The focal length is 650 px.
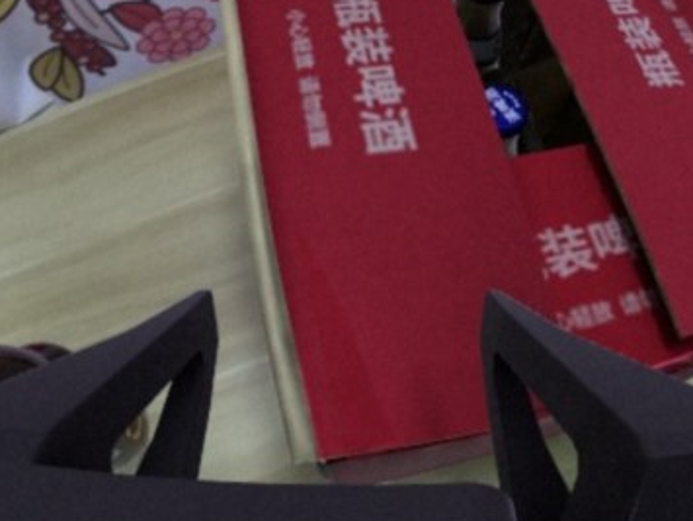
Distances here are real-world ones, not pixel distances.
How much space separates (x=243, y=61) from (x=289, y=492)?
0.204 metres

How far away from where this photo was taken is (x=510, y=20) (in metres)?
0.396

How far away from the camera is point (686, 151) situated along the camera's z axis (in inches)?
8.71

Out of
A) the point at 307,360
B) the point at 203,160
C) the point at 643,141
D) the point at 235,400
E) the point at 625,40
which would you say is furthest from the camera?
the point at 203,160

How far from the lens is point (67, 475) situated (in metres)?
0.062

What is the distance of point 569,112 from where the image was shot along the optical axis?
42.9 cm

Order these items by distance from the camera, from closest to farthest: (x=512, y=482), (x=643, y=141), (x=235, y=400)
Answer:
1. (x=512, y=482)
2. (x=643, y=141)
3. (x=235, y=400)

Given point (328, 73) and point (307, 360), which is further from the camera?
point (328, 73)

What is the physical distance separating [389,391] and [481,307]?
0.041m

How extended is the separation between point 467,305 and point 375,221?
4.1cm

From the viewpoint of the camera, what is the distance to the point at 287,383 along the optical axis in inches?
7.55

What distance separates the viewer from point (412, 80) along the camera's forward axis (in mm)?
237

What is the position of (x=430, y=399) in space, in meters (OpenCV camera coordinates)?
(0.025, 0.042, 0.193)

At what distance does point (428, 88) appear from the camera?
23.6 cm

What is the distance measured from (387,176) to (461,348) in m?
0.064

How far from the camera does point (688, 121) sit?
0.227m

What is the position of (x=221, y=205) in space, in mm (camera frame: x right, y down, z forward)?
(-100, -44, 513)

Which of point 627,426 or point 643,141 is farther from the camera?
point 643,141

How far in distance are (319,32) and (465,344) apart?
133mm

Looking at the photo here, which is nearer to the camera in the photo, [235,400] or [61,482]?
[61,482]

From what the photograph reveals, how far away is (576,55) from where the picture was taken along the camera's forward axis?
0.238m

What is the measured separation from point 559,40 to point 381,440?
169 millimetres

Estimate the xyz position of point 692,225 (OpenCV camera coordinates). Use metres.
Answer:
(0.123, -0.012, 0.208)
